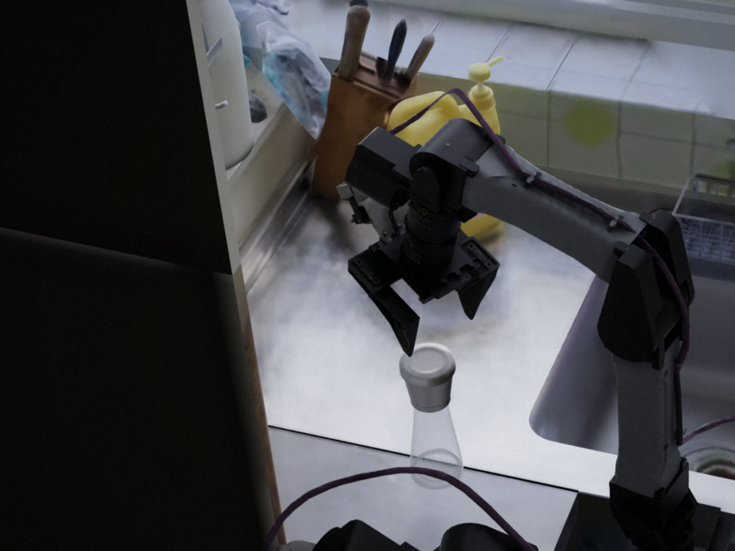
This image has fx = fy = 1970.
Of the wooden handled knife seen at [353, 50] and the lidded container seen at [420, 368], the one nearer the lens is the lidded container.
Along the camera's viewing axis, the wire rack seen at [701, 242] is 2.65 metres out.
The spot at [357, 37] sits 2.60 metres from the camera.
The image puts the brown handled knife seen at [417, 59] at a depth of 2.61 metres.
Measured from the camera, the farther of the spot at [503, 543] and the dark handled knife seen at [395, 43] is the dark handled knife seen at [395, 43].
